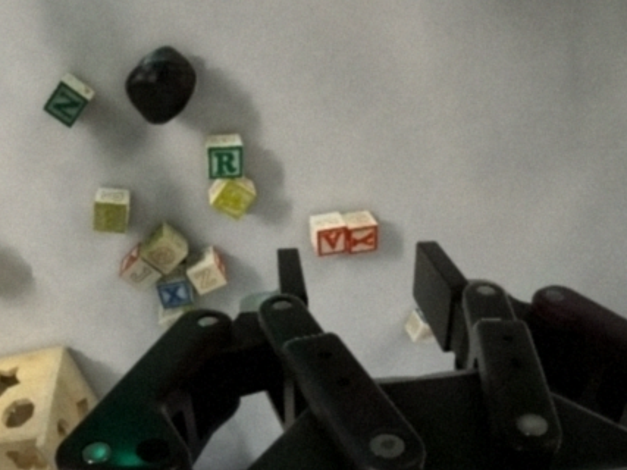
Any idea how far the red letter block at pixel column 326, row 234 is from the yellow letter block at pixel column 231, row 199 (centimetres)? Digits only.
9.9
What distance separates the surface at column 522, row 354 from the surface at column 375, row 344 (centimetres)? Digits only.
53.7
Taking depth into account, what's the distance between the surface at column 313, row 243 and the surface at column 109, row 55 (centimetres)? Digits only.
26.2
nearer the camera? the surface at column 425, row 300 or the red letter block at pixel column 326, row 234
surface at column 425, row 300
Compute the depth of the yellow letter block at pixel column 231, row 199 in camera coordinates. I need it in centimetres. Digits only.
44.3
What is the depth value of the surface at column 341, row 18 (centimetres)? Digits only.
41.4
